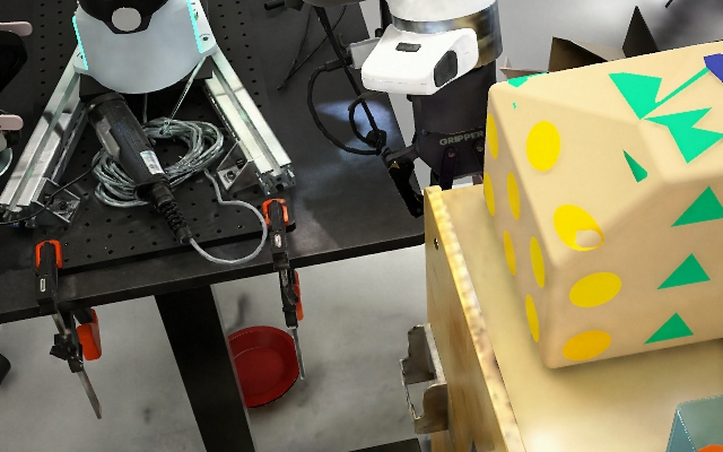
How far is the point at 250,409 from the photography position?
1.95 m

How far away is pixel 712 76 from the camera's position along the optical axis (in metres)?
0.70

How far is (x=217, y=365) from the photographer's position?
1.50m

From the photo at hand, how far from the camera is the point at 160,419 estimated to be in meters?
1.95

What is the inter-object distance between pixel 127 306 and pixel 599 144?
5.148 ft

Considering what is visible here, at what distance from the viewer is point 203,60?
1.41m

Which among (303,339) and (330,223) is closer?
(330,223)

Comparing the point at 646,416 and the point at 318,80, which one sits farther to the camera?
the point at 318,80

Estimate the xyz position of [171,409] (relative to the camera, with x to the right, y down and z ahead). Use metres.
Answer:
(-0.342, 0.329, 1.961)

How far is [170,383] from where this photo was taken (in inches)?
78.66

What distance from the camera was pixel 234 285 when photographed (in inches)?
84.32

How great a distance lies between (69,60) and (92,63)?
0.422 ft

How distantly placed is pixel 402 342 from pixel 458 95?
1178mm

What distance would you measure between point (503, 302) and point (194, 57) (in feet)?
2.36

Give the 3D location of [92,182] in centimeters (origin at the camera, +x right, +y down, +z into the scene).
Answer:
(-32.9, -5.3, 133.6)

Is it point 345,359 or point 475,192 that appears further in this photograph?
point 345,359

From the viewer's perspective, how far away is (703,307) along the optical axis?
0.74 meters
